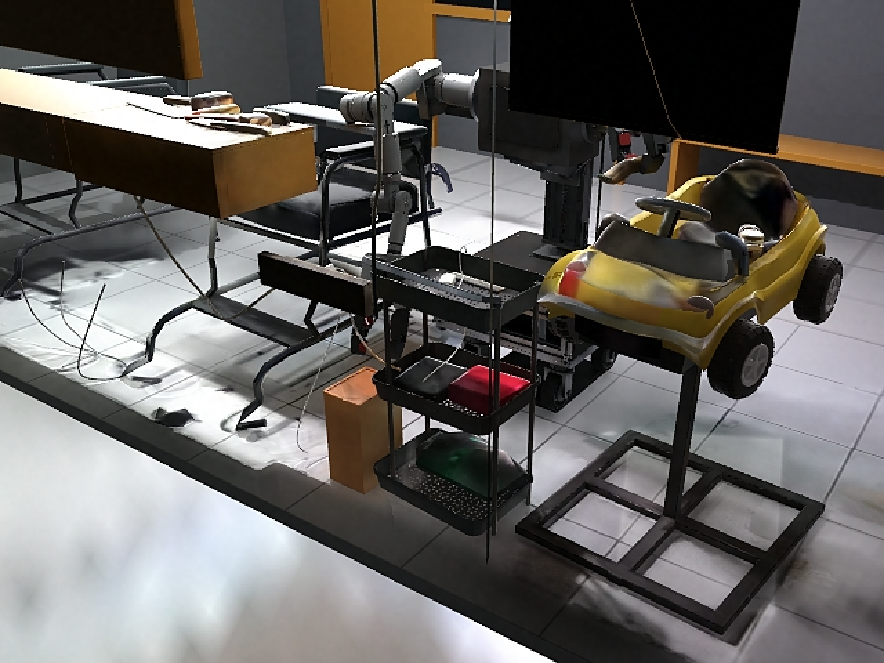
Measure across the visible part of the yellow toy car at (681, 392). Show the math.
Real size ~ 104.5 cm
Edge pixels: (661, 606), (703, 176)
Apparent size = sqrt((703 - 661)**2 + (606 - 176)**2) = 432 px
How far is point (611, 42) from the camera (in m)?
1.50
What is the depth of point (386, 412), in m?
2.38
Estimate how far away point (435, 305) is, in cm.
203.3
